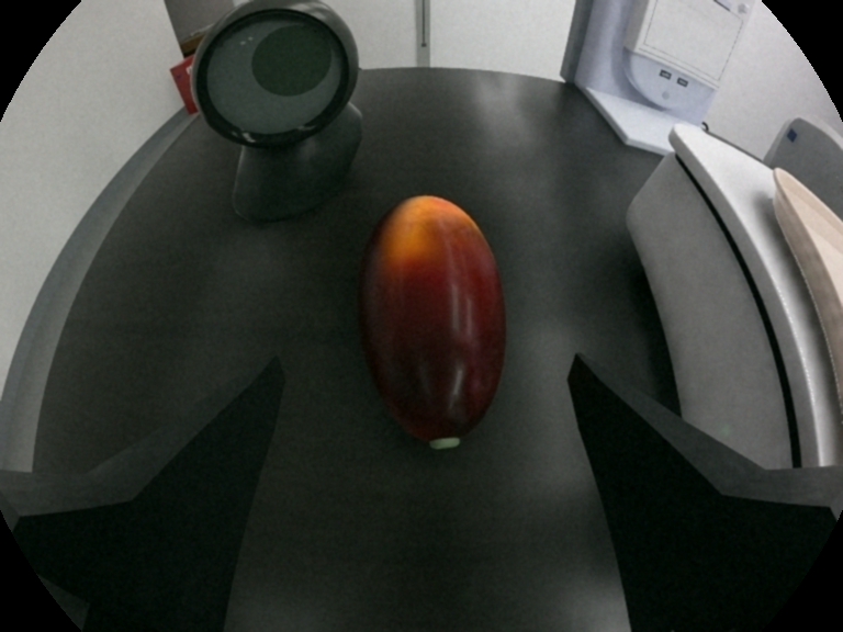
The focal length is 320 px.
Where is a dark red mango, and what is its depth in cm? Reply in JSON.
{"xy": [425, 316], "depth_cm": 11.1}
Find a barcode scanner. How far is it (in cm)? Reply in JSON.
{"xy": [310, 54], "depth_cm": 12.3}
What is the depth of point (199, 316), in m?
0.179
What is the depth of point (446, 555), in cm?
12.0
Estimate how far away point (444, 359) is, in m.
0.108
